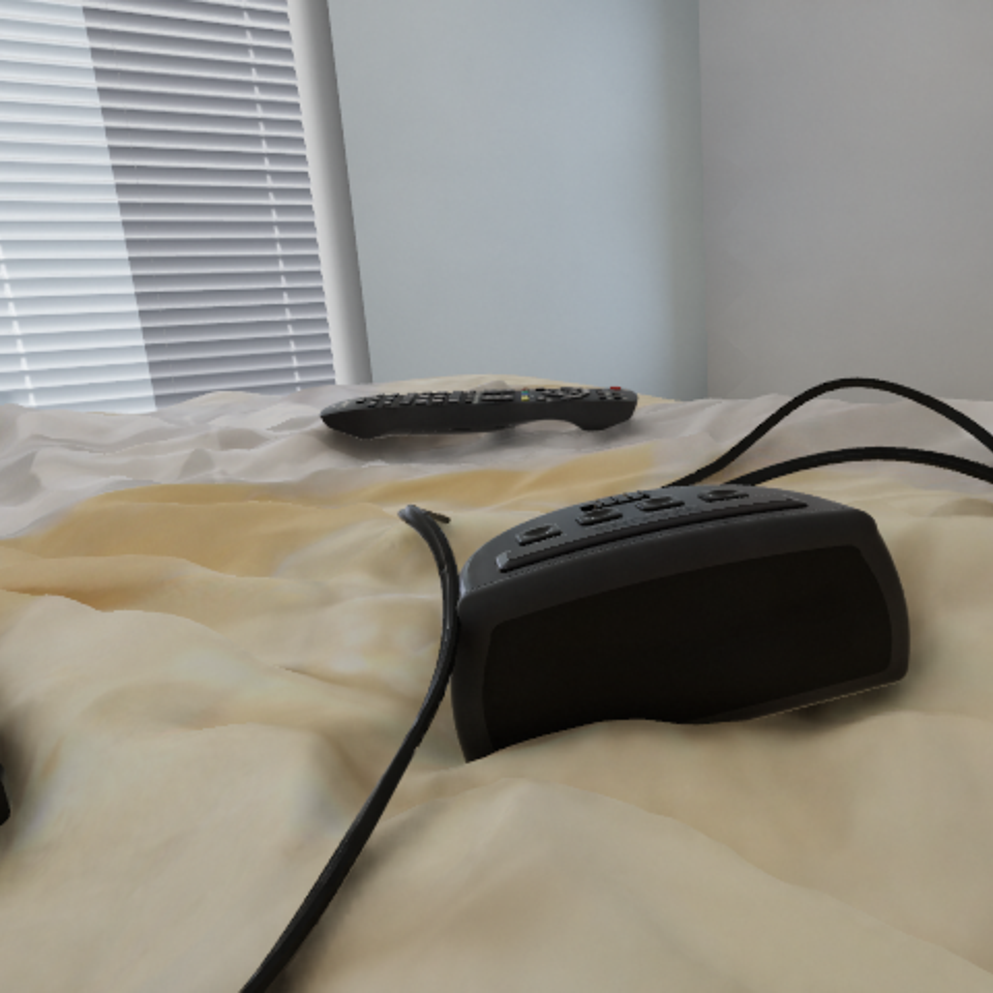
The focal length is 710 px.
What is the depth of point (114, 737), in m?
0.140
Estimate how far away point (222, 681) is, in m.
0.160
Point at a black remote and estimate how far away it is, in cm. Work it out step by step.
Position in the image: (584, 410)
Edges: (320, 416), (637, 407)
Apparent size = √((637 - 320)² + (416 - 407)²) = 317 px
Physical size ≈ 20.1 cm
Distance = focal length × physical size / apparent size = 710 × 20.1 / 317 = 45.0 cm
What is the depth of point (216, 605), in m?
0.216
